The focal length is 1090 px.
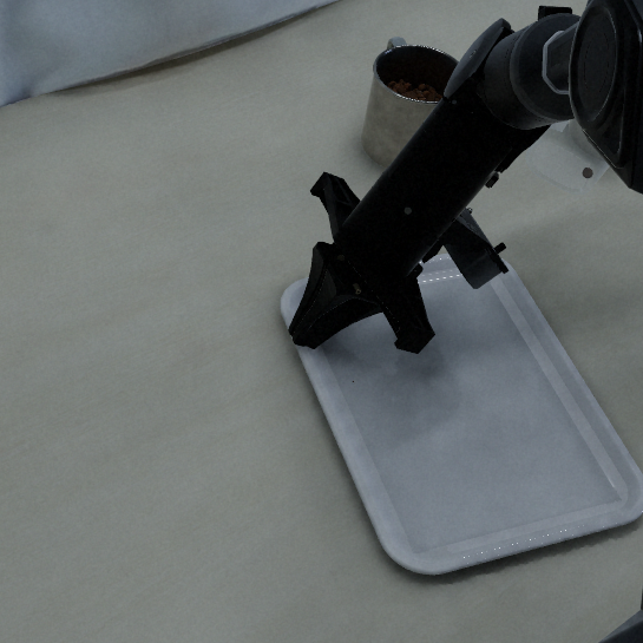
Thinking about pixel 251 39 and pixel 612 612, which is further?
pixel 251 39

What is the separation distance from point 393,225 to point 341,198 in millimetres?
86

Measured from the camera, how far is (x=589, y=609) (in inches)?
27.14

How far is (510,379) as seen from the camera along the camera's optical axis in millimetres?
804

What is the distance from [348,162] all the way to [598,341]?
267 millimetres

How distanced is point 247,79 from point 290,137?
89 millimetres

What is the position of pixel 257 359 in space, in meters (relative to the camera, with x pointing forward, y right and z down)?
(0.792, -0.046, 0.027)

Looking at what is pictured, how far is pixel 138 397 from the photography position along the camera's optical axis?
0.76 meters

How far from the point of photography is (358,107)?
100.5 centimetres

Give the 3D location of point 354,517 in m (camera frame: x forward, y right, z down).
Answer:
(0.713, 0.022, 0.128)

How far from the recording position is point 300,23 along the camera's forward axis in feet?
3.56

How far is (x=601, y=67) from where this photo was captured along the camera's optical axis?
0.43m

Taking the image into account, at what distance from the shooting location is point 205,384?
0.77m

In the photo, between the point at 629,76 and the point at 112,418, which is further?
the point at 112,418

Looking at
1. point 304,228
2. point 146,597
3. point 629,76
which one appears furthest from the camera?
point 304,228

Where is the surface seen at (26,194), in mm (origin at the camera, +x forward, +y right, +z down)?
(877, -237, -102)

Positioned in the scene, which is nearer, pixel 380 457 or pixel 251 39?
pixel 380 457

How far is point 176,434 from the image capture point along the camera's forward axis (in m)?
0.74

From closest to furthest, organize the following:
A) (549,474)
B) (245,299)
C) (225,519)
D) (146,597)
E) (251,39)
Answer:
(146,597) → (225,519) → (549,474) → (245,299) → (251,39)

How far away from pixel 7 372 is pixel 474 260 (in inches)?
13.15

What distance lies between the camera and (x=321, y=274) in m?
0.76

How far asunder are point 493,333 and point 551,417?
8.4cm

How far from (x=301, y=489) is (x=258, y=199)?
11.12 inches
